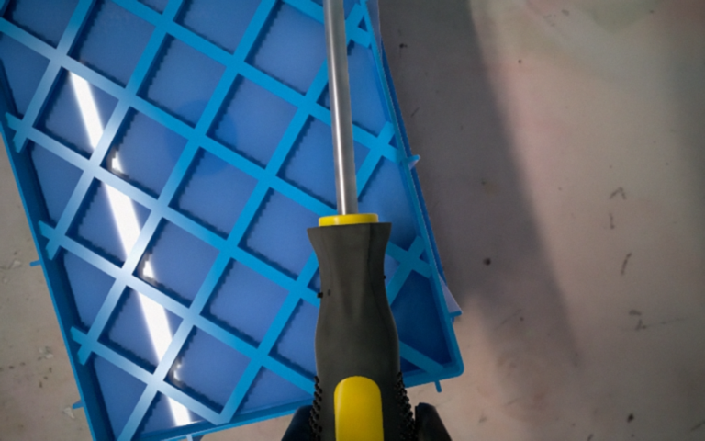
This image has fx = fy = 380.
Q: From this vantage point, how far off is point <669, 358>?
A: The depth is 167 millimeters.
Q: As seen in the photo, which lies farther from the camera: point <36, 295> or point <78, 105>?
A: Point <36, 295> is more distant.
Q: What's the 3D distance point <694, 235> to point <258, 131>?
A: They're about 186 millimeters apart.
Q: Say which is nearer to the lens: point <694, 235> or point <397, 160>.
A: Point <397, 160>, I think.
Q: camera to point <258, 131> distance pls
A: I'd say 115 millimeters.
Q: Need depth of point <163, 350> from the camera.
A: Roughly 121 millimeters from the viewpoint.
